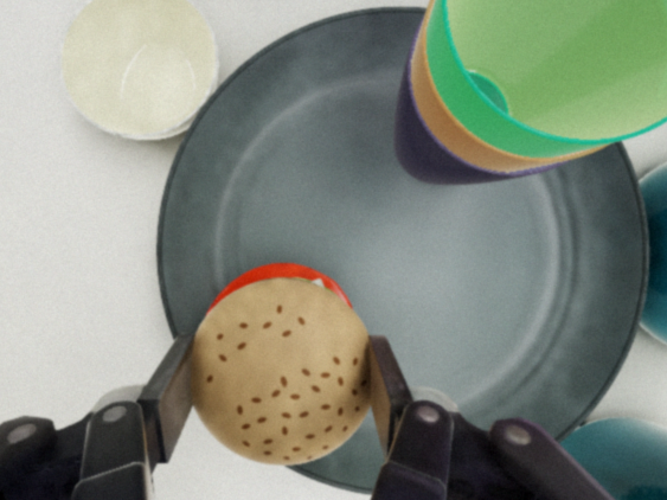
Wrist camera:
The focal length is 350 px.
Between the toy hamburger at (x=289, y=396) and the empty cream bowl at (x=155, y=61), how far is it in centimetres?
21.2 centimetres or so.
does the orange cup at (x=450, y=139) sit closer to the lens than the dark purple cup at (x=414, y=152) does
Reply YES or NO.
YES
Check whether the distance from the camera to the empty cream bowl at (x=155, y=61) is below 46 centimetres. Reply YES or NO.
YES
